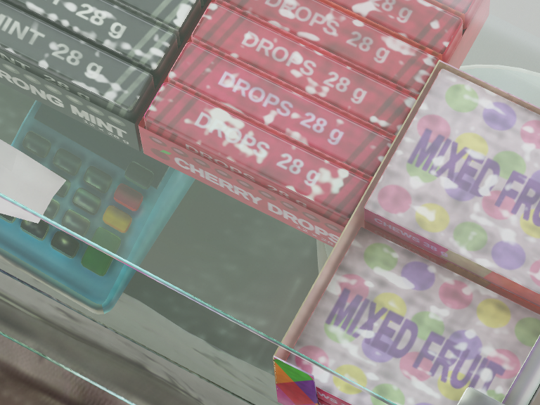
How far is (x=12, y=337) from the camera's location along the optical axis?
152.2 cm

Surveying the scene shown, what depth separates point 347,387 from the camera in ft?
4.401

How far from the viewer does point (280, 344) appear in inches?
50.31

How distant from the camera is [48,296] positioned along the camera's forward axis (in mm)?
1410

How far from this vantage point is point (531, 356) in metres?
1.270

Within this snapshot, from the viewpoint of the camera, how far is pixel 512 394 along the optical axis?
126.5 cm
